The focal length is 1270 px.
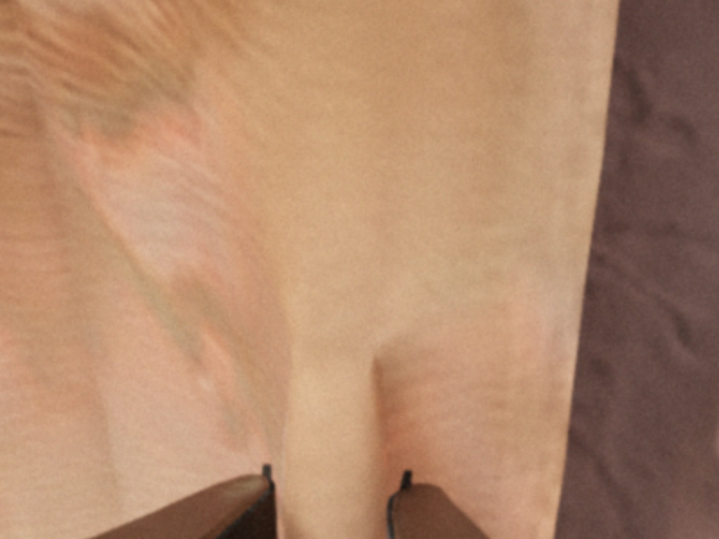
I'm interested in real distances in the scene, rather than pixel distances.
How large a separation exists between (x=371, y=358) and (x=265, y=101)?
1.07 inches

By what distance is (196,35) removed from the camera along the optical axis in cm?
13.2

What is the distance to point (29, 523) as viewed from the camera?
24.1 centimetres

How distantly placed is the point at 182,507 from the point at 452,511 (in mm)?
22

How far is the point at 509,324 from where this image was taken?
112 mm

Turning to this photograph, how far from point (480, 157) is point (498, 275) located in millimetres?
11

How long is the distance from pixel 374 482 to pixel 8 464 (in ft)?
0.439

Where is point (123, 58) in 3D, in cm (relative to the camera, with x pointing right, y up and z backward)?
(-2.8, 2.5, -15.1)

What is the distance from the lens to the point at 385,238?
0.116 metres

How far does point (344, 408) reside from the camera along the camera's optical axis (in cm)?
11.5

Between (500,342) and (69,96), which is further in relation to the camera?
(69,96)

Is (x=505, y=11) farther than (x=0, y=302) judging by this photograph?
No

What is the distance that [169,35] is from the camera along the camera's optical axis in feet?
0.451

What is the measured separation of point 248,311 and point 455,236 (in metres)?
0.039

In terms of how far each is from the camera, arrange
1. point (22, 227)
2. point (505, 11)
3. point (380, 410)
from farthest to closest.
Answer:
point (22, 227) → point (380, 410) → point (505, 11)

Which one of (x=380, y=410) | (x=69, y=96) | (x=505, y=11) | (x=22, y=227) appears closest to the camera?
(x=505, y=11)

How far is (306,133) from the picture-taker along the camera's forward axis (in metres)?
0.118

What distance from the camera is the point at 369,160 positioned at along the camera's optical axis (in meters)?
0.115

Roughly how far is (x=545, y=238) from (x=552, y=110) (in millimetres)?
12

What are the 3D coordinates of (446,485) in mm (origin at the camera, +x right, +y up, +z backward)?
(9, -22, -127)

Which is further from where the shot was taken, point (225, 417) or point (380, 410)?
point (225, 417)

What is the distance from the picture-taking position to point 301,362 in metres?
0.118

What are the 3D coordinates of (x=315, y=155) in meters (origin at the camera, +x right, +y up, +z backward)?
(-0.004, 0.011, -0.118)
